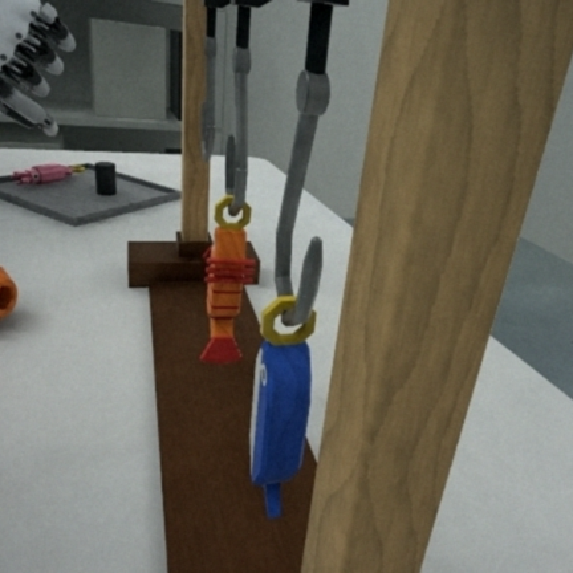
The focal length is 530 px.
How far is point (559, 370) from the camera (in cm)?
174.5
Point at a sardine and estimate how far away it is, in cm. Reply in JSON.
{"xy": [287, 433], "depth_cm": 14.1}
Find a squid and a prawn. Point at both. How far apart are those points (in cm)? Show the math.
Squid: at (53, 171), depth ≈ 49.4 cm
Prawn: at (227, 295), depth ≈ 21.6 cm
Offset across the image ≈ 24.4 cm
Depth offset = 49.4 - 21.6 = 27.8 cm
Straight-line distance = sqrt(offset across the image^2 + depth offset^2) = sqrt(24.4^2 + 27.8^2) = 37.0 cm
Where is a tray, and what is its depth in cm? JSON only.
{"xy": [85, 206], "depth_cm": 45.5}
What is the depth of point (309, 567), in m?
0.097
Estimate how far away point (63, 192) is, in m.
0.479
